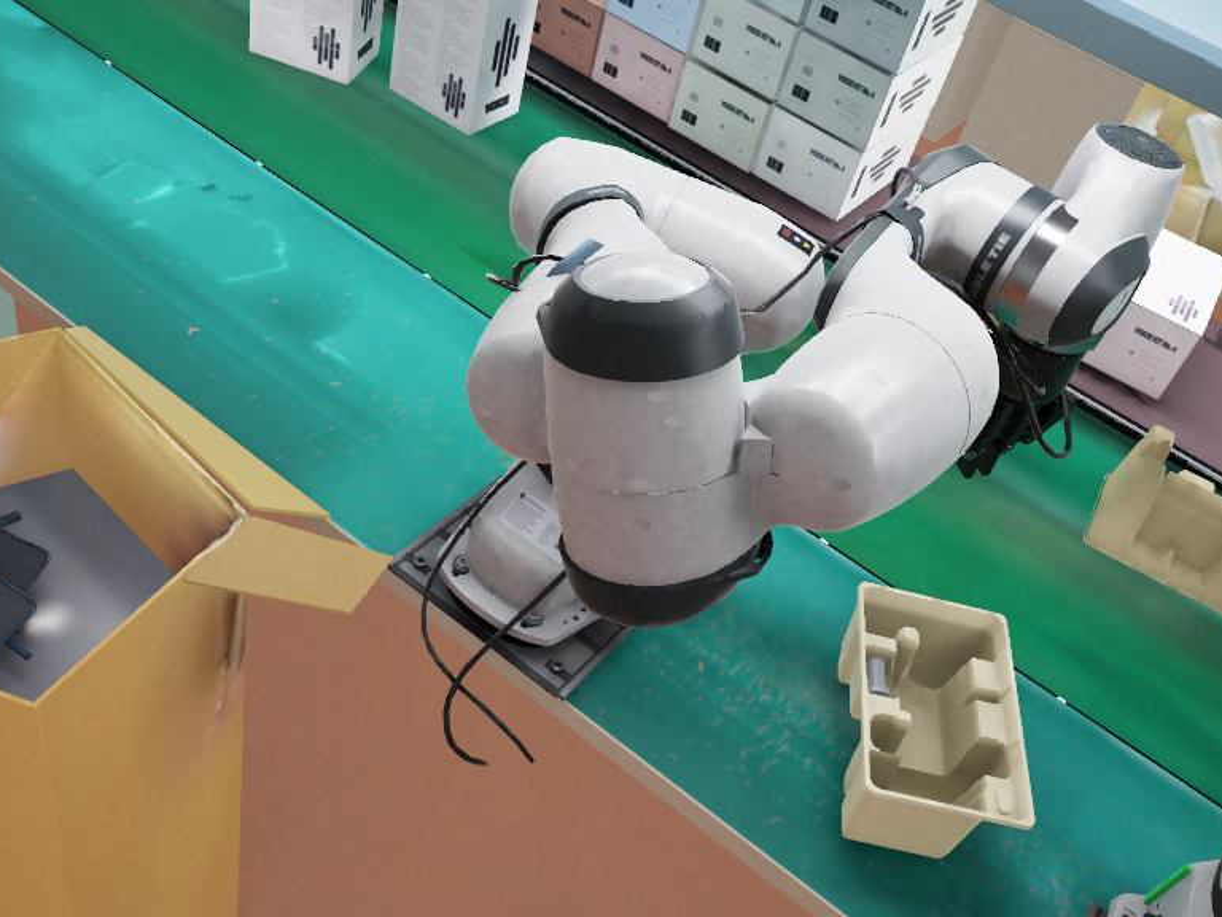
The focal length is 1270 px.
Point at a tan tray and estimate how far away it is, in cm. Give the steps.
Location: (961, 688)
Opposite edges: (933, 598), (938, 857)
Apparent span = √((938 − 933)² + (857 − 598)²) = 259 px
Physical span ≈ 22.9 cm
Distance = focal length × physical span / apparent span = 1270 × 22.9 / 259 = 112.3 cm
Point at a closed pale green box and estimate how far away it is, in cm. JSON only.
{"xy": [731, 109], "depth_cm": 177.7}
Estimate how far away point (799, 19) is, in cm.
166.8
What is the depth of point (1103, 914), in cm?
107.0
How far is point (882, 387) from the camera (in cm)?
68.2
